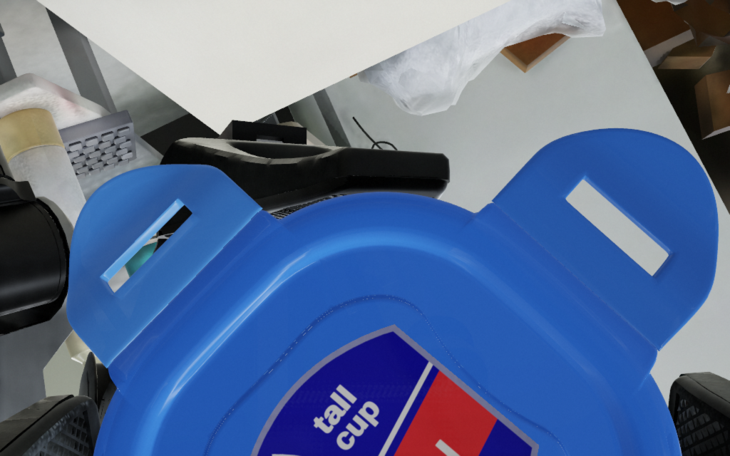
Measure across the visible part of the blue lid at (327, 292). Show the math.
Physical size ≈ 9.9 cm
Opposite edges: (67, 292), (709, 292)
Size in pixels = 709 - 67 = 642 px
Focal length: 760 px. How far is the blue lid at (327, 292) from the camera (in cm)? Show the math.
Distance from the camera = focal length * physical size / size in pixels = 760 * 9.9 / 642 = 11.7 cm
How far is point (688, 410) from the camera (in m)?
0.110
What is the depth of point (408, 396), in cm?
11.4
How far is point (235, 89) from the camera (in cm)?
79.9
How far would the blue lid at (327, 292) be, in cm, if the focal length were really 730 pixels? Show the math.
Distance from the camera = focal length * physical size / size in pixels = 730 * 9.9 / 642 = 11.3 cm
